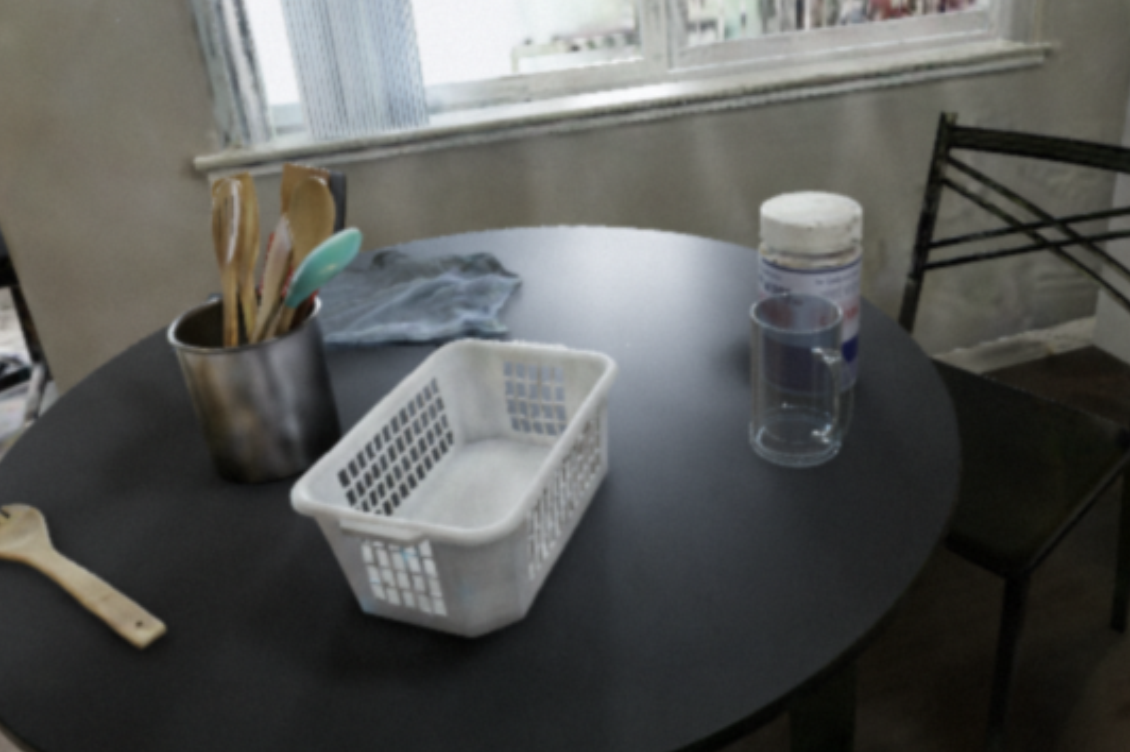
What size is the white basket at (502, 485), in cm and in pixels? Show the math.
Actual size: about 30.5 cm
Opposite edges: (358, 599), (610, 359)
Size in the image = sqrt((610 - 358)^2 + (599 - 359)^2) = 348 px
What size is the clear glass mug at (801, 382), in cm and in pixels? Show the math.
Actual size: about 17.1 cm
Opposite edges: (801, 293), (801, 466)
Size in the image = 466 - 293 = 173 px
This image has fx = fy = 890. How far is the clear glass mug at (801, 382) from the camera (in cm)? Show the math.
Depth = focal length * actual size / size in the image = 890 * 17.1 / 173 = 88.0 cm
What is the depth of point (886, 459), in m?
0.880
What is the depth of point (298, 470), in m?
0.914
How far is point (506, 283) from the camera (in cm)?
131.4
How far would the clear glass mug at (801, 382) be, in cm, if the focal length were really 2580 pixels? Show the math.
Depth = focal length * actual size / size in the image = 2580 * 17.1 / 173 = 255.0 cm
